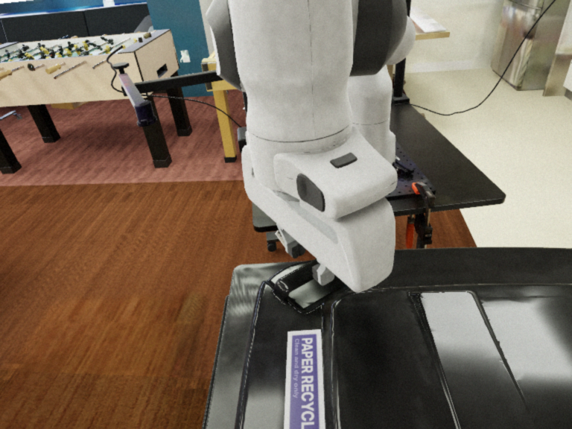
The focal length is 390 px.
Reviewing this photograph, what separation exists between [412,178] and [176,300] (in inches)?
50.96

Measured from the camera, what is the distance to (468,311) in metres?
0.350

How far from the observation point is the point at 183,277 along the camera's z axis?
1.954 meters

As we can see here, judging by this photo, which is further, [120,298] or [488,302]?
[120,298]

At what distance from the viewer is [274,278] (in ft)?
1.491

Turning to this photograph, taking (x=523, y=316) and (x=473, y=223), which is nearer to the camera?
(x=523, y=316)

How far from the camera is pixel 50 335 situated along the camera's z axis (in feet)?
5.648

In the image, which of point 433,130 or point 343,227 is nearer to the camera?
point 343,227

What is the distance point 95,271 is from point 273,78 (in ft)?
6.845

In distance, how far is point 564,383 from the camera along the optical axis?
0.961 ft

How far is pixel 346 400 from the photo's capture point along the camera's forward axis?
0.301 metres

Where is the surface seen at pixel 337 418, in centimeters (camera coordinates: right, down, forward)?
(3.9, 15.4, 29.2)

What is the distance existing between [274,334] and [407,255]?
0.185m

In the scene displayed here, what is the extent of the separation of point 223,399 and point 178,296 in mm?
1569

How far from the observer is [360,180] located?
0.278 meters

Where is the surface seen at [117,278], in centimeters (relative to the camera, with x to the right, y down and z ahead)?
(-87.1, 32.9, 199.2)

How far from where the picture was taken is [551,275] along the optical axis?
0.405 m
